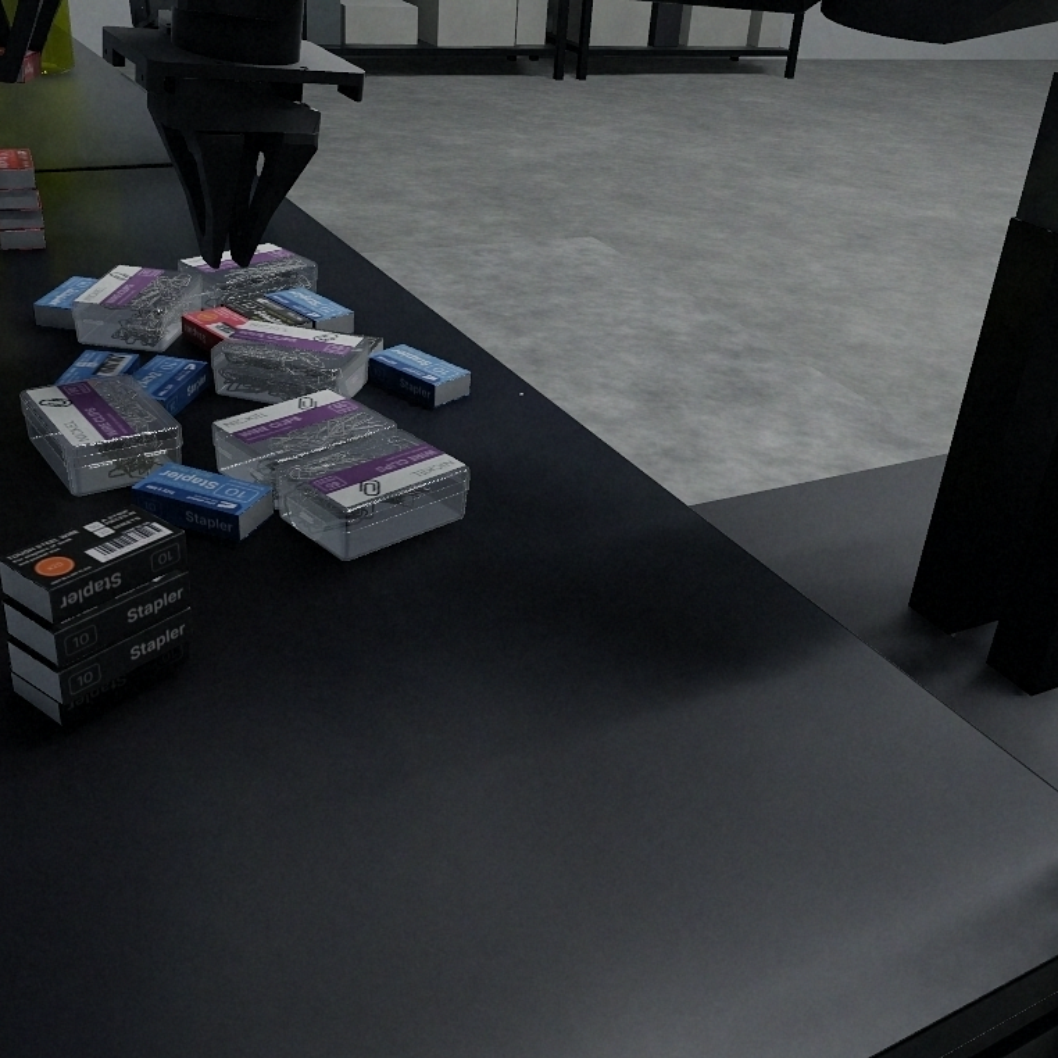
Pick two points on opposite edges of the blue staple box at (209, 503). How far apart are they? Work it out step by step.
Actual size ≈ 5.6 cm
Opposite edges: (134, 484), (269, 518)
Size in pixels = √((269 − 134)² + (518 − 484)²) = 139 px
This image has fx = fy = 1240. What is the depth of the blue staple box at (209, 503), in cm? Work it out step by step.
Distance = focal length × actual size ÷ size in pixels = 1240 × 5.6 ÷ 139 = 50.0 cm
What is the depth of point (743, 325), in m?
2.459
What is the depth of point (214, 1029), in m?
0.305
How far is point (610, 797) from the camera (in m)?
0.390
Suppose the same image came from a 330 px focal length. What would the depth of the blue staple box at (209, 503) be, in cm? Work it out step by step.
Distance = focal length × actual size ÷ size in pixels = 330 × 5.6 ÷ 139 = 13.3 cm
